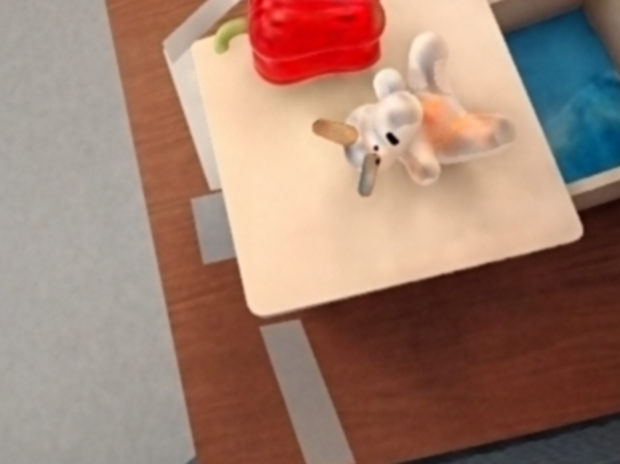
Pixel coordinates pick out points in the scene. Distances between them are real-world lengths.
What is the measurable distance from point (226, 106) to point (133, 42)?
187 millimetres

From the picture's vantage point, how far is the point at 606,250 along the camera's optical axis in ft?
1.018

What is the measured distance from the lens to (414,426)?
297mm

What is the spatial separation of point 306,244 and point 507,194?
91mm

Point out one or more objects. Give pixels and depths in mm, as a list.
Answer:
- plush toy animal [412, 120]: 181 mm
- red bell pepper [310, 5]: 197 mm

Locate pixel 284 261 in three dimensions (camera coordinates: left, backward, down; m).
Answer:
(0.012, -0.220, 0.014)

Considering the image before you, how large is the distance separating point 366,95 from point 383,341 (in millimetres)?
157

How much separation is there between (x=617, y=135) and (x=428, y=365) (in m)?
0.168

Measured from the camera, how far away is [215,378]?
311 millimetres

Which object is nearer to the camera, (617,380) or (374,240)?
(374,240)

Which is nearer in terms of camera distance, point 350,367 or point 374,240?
point 374,240

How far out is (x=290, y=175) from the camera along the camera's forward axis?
0.748ft

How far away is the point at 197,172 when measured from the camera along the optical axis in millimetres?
341

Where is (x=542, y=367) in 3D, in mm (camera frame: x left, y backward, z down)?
(-137, -299, 80)

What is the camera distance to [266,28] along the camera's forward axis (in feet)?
0.636

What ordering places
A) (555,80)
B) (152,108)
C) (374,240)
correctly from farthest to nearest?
(152,108)
(555,80)
(374,240)

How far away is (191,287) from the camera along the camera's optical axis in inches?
12.77

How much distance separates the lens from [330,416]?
30.1 cm
